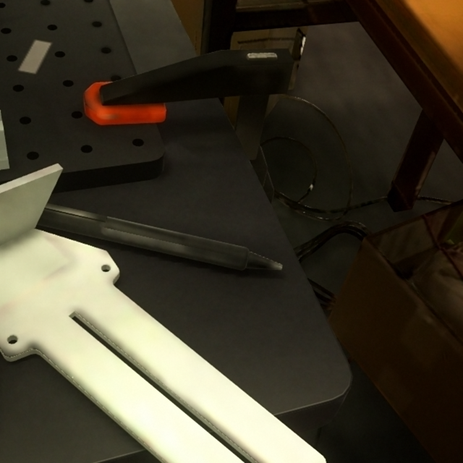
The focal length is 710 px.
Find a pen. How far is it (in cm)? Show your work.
Location: (231, 258)
Edge pixels: (158, 251), (163, 228)
Apparent size = sqrt((163 - 158)**2 + (251 - 228)**2) = 24 px
Actual size ~ 1.1 cm
Depth = focal length * actual size / apparent size = 710 * 1.1 / 24 = 32.5 cm
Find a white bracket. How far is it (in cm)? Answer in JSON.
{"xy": [35, 299], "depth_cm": 29.5}
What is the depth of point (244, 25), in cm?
105.9
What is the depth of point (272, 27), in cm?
107.8
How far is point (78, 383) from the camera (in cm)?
27.3
